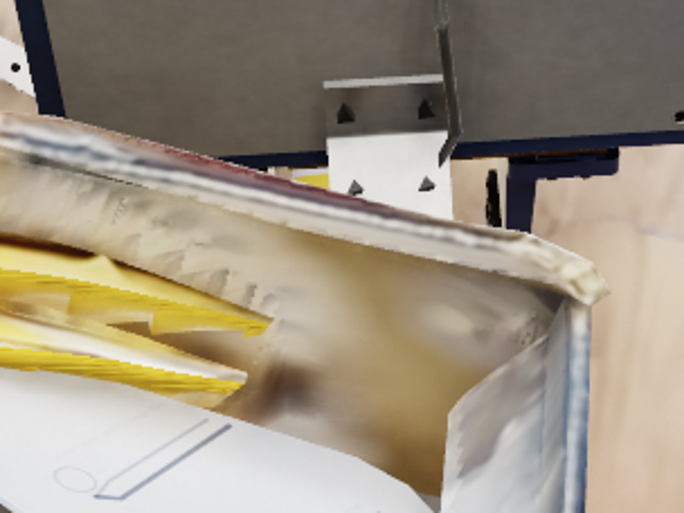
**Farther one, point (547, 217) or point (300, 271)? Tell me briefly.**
I'd go with point (547, 217).

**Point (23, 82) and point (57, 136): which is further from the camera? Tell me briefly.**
Point (23, 82) is the more distant one.

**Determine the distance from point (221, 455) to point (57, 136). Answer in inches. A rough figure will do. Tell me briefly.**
About 4 inches apart.

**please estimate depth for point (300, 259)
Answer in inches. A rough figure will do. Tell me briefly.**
Maybe 21 inches.

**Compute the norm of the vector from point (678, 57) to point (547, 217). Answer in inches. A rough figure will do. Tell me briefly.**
Best guess: 6 inches.

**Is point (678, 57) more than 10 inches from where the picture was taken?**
yep

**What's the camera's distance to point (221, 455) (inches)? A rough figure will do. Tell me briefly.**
Maybe 23 inches.

